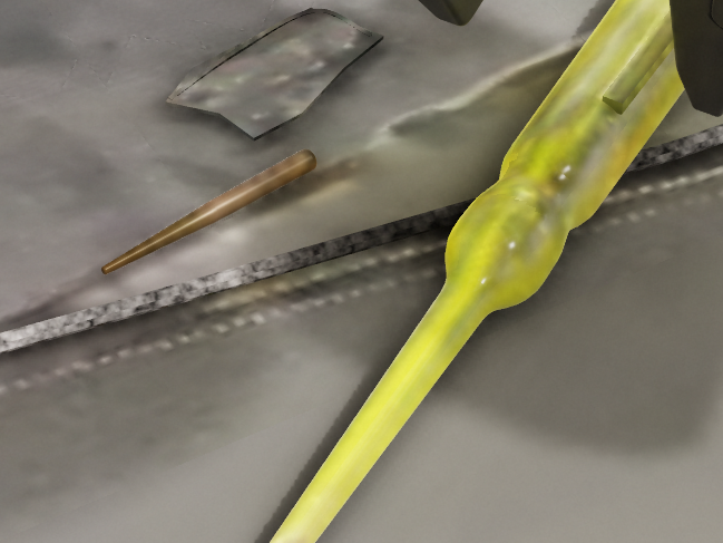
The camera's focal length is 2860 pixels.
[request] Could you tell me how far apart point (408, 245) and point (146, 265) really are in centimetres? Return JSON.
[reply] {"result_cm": 3.5}
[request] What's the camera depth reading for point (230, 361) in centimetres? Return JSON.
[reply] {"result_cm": 36.6}
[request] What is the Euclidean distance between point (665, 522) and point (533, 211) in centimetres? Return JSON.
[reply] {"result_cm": 4.5}
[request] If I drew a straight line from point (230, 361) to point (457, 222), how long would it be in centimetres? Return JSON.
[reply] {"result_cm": 3.4}
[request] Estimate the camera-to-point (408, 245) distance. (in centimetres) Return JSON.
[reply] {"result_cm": 38.1}
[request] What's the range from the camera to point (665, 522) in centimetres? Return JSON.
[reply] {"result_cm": 34.8}
